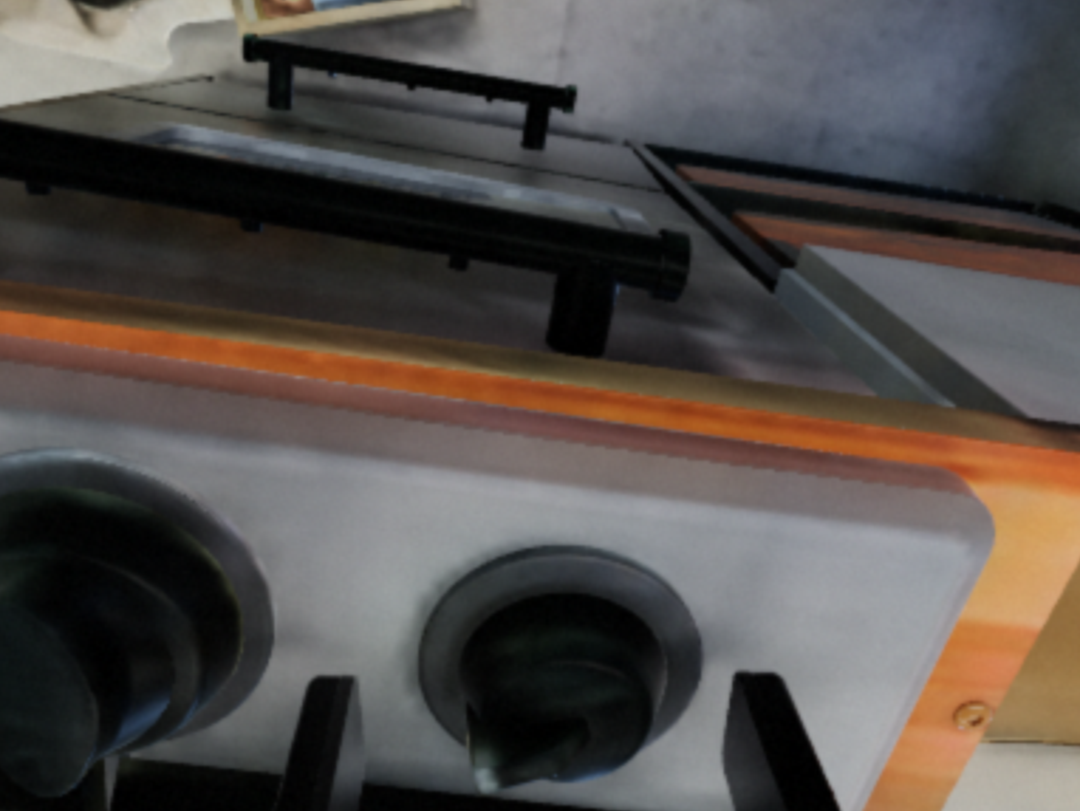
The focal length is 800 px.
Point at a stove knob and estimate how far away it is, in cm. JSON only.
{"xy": [569, 671], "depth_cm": 12.3}
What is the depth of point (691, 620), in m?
0.134
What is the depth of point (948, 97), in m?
0.640
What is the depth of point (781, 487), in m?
0.128
